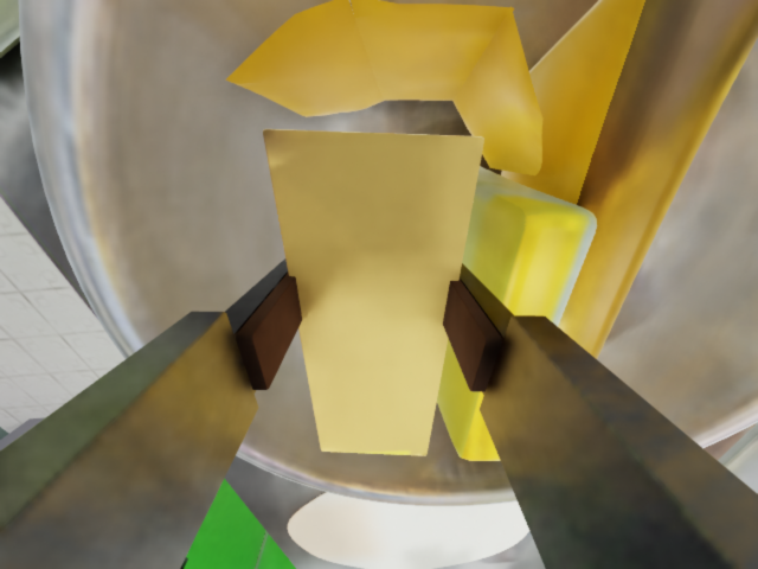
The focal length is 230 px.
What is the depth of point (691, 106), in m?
0.062
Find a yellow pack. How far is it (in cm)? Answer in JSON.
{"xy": [412, 39], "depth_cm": 6.3}
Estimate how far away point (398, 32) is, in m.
0.060
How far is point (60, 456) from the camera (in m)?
0.020
